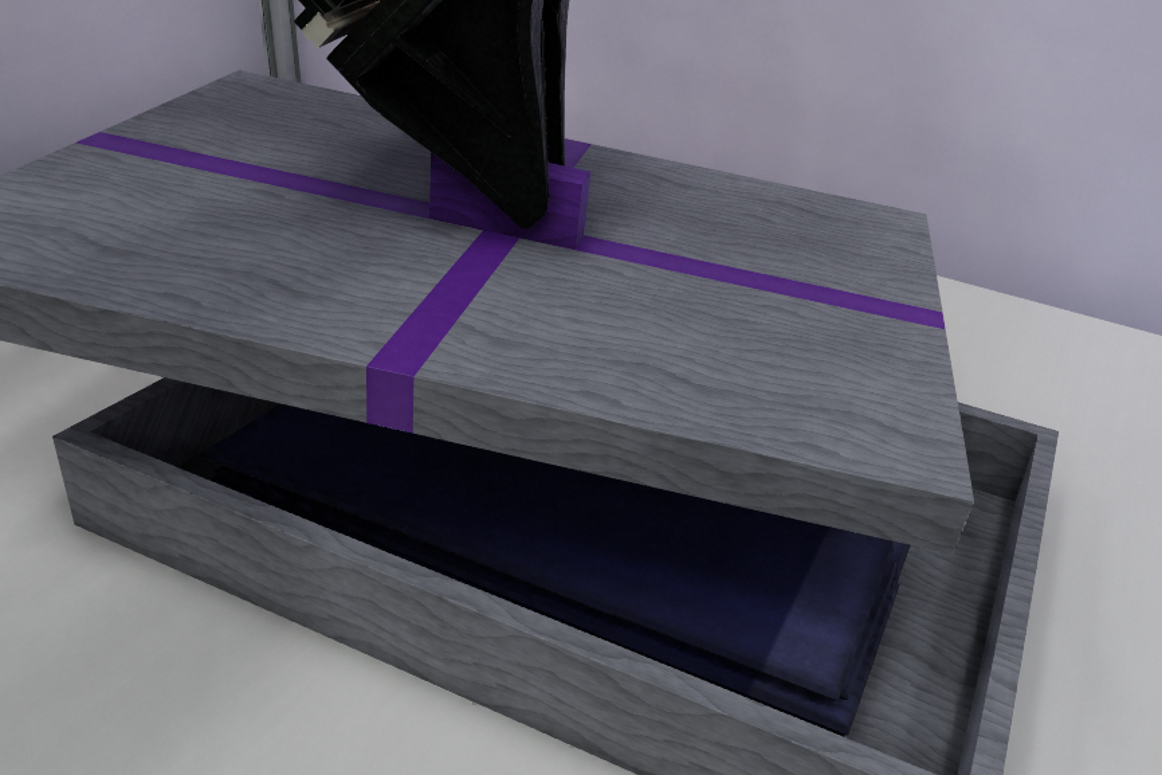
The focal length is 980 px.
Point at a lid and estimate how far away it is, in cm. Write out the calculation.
Location: (215, 270)
Edge pixels: (4, 174), (955, 387)
Apparent size = sqrt((955 - 4)^2 + (387 - 174)^2) = 975 px
Real size ≈ 33.3 cm
Distance from the camera = focal length * real size / apparent size = 980 * 33.3 / 975 = 33.5 cm
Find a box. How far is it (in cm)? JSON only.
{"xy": [769, 766], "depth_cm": 26.7}
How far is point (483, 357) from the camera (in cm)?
29.2
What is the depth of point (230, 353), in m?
0.28
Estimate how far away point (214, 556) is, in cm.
33.0
